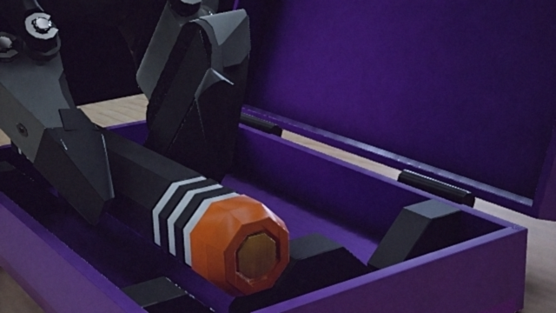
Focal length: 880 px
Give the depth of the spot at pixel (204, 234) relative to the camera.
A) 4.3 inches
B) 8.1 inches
B
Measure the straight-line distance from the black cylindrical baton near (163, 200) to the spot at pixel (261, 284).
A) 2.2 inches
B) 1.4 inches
B
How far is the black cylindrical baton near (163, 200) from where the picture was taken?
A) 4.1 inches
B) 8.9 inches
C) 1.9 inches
B
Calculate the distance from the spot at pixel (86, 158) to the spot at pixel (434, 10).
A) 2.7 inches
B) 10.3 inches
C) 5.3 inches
C
